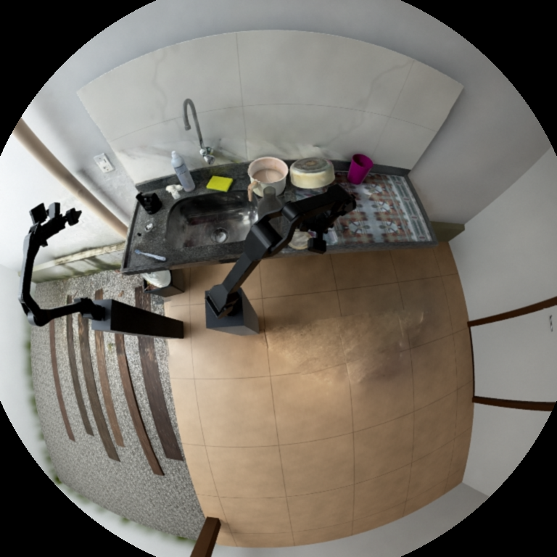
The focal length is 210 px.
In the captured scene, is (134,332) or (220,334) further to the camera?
(220,334)

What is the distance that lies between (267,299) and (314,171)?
105.7cm

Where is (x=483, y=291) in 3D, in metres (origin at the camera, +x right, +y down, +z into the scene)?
(2.005, 0.124, 1.349)

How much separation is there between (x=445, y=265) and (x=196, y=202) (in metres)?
2.317

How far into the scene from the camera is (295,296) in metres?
1.609

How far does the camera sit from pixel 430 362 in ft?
4.691

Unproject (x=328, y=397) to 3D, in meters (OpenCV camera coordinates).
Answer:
(0.375, 0.900, 1.375)

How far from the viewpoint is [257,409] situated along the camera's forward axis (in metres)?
1.348

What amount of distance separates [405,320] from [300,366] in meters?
0.972

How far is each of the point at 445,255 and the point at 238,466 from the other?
2.814 meters

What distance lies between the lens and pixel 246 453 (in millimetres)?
1225

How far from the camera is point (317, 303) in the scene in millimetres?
1593

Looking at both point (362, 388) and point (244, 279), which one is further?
point (362, 388)

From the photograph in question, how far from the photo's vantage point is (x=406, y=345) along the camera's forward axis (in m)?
1.483

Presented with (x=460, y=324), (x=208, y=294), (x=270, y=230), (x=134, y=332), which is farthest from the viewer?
(x=460, y=324)

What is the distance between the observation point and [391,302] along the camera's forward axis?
1594 mm

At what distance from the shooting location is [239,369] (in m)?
1.439
